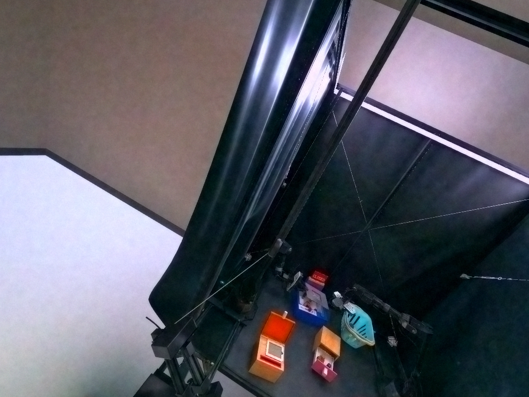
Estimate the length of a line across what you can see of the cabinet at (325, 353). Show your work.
True span ~ 24.4 cm
Edges: (322, 376), (329, 329)
Apparent span = sqrt((329 - 322)**2 + (376 - 329)**2) = 48 px
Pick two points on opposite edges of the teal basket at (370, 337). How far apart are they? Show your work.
True span ~ 20.8 cm
Edges: (341, 326), (371, 322)
Apparent span = sqrt((371 - 341)**2 + (326 - 322)**2) = 30 px
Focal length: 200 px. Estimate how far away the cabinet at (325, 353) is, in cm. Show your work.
Depth = focal length * true span / apparent span = 200 * 24.4 / 48 = 101.7 cm
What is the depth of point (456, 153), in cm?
108.2
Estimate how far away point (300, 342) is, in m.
1.106
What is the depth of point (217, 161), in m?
0.389
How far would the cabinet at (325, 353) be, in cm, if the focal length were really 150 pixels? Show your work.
Depth = focal length * true span / apparent span = 150 * 24.4 / 48 = 76.2 cm
